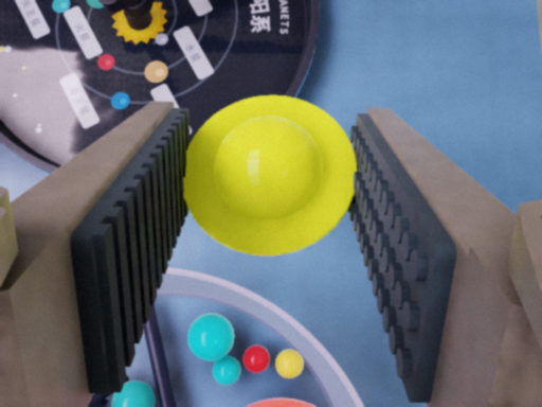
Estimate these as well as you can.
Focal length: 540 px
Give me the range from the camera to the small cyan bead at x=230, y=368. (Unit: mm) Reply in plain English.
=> Relative to the camera, the small cyan bead at x=230, y=368 sits at a depth of 163 mm.
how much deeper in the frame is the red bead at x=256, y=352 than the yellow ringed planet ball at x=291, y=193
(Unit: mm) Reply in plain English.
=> How much farther the red bead at x=256, y=352 is than the yellow ringed planet ball at x=291, y=193 from the camera: 75 mm.
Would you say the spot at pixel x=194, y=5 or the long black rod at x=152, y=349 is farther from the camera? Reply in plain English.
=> Between the long black rod at x=152, y=349 and the spot at pixel x=194, y=5, the one that lies farther from the camera is the spot at pixel x=194, y=5.
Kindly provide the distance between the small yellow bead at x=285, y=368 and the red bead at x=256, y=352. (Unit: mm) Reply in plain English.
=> As the crow flies, the small yellow bead at x=285, y=368 to the red bead at x=256, y=352 is 10 mm.
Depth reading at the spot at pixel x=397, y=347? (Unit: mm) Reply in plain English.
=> Relative to the camera, the spot at pixel x=397, y=347 sits at a depth of 61 mm.
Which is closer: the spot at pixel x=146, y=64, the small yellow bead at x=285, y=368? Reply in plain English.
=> Of the spot at pixel x=146, y=64 and the small yellow bead at x=285, y=368, the one in front from the camera's view is the small yellow bead at x=285, y=368.
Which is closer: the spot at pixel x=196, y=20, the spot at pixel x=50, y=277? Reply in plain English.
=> From the camera's viewpoint, the closer of the spot at pixel x=196, y=20 and the spot at pixel x=50, y=277 is the spot at pixel x=50, y=277.
